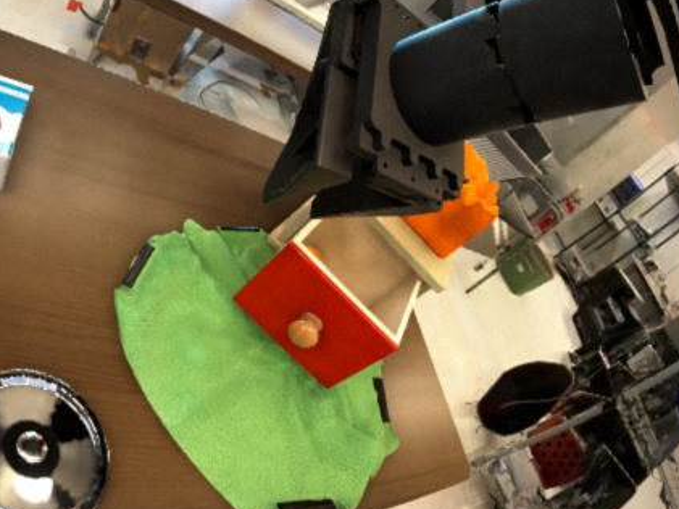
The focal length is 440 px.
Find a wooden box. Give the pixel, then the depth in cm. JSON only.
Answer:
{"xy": [305, 319], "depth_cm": 32.7}

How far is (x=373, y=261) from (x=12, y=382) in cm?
32.4

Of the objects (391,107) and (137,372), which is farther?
(137,372)

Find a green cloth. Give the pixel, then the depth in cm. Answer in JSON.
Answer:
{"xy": [231, 376], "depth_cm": 31.7}

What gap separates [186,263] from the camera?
34.4 centimetres

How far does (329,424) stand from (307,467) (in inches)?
1.85

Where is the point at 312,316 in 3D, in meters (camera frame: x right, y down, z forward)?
(-0.021, 0.046, 0.325)

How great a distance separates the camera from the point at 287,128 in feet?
6.69

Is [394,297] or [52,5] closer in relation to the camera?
[394,297]

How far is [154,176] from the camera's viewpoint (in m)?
0.38

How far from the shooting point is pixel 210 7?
1.172 ft

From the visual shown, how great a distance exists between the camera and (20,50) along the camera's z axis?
0.32 m

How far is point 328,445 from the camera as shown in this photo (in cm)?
33.6

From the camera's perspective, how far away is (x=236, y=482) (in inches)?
10.55

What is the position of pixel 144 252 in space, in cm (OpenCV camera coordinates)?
(-15.1, 0.0, 31.7)

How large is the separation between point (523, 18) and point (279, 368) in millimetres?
308

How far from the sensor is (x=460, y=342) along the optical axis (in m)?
2.02

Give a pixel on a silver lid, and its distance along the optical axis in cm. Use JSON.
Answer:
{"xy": [39, 463], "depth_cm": 18.9}

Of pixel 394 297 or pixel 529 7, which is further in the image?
pixel 394 297

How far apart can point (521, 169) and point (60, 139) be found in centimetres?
102.6
